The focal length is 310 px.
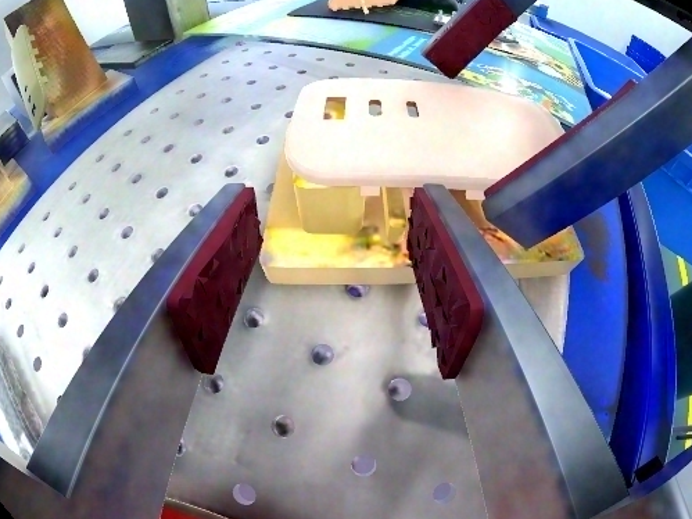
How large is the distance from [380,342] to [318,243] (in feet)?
0.11

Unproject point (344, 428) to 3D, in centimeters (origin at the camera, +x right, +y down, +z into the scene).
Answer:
(-0.1, 4.6, 7.5)

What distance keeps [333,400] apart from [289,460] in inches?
0.84

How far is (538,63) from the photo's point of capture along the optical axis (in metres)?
0.20

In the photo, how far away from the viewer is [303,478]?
0.07m

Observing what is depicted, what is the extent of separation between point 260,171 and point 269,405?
0.301ft

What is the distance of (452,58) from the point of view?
0.321 ft

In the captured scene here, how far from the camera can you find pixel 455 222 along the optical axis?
0.171 feet

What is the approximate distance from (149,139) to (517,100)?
18.6 centimetres

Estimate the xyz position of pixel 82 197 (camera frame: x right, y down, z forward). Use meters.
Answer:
(-0.140, -0.028, 0.119)

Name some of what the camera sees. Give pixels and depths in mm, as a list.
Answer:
- wooden stand [11,190]: 119 mm
- peach cover [398,149]: 72 mm
- colourful printed board [411,42]: 203 mm

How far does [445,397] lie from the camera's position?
0.08 m

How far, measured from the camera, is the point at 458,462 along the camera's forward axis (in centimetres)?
6.9

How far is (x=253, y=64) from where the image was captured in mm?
182

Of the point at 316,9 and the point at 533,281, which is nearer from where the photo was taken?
the point at 533,281

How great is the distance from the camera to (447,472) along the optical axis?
0.07 m

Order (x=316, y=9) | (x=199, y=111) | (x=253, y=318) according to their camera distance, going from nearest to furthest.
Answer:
(x=253, y=318)
(x=199, y=111)
(x=316, y=9)

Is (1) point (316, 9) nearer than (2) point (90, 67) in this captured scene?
No
